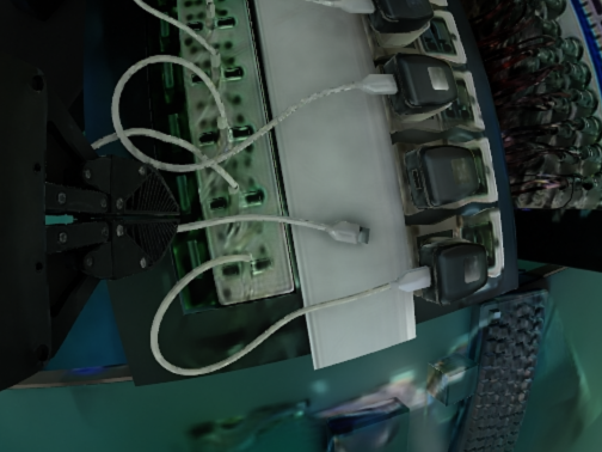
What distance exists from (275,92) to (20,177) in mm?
218

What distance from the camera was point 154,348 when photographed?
6.58 inches

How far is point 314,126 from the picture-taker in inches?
10.18

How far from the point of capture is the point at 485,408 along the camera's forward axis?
1.183 feet

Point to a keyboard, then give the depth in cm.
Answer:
[487, 432], 36.7 cm

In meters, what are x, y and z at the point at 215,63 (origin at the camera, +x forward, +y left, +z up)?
(0.239, 0.065, 0.127)

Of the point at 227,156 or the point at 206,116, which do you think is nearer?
the point at 227,156

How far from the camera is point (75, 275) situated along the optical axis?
107 millimetres

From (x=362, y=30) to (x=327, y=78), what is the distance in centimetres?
6.5

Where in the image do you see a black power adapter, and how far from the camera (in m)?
(442, 171), 0.218 m

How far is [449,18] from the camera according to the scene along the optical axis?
0.285 m

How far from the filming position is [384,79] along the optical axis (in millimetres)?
219

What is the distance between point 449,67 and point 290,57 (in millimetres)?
125

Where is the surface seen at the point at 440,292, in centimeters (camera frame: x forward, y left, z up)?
(21.9, -9.7, -4.5)

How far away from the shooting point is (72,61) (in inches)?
25.25

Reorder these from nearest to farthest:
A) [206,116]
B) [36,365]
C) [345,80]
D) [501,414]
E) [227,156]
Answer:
[36,365]
[227,156]
[206,116]
[345,80]
[501,414]

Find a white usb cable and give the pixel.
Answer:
(266, 334)

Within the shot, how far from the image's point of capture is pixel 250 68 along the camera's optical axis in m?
0.251

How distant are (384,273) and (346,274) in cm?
3.3

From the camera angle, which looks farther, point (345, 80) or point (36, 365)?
point (345, 80)
